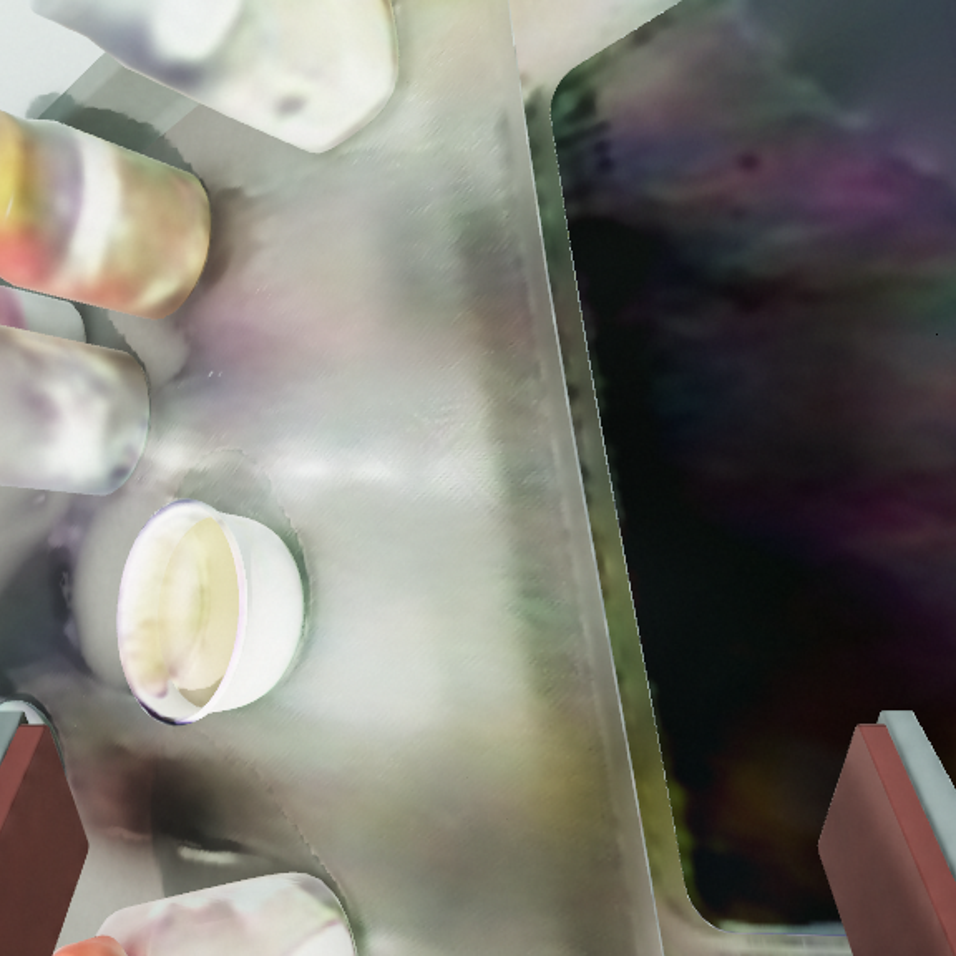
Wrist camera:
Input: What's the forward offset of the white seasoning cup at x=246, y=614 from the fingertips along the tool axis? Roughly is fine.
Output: 28 centimeters.
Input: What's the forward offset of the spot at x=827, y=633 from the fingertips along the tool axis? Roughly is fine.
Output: 17 centimeters.
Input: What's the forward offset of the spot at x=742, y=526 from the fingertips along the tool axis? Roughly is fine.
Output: 21 centimeters.
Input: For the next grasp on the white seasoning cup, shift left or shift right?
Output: Left.
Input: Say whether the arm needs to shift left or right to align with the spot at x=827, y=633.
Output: Right.
